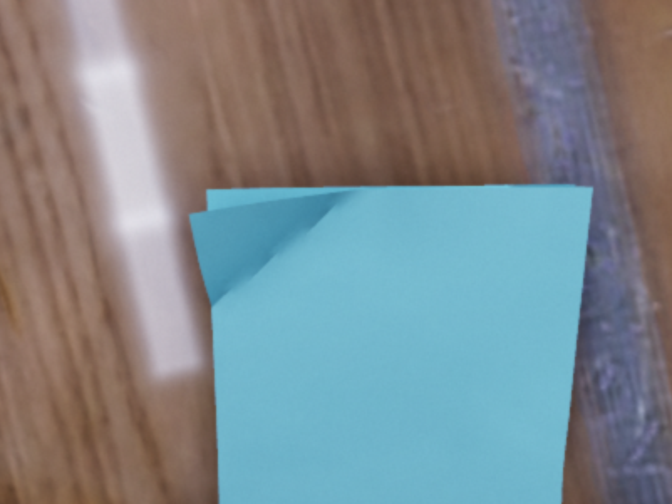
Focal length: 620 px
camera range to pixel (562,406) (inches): 5.2
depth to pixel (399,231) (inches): 4.9
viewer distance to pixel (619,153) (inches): 5.7
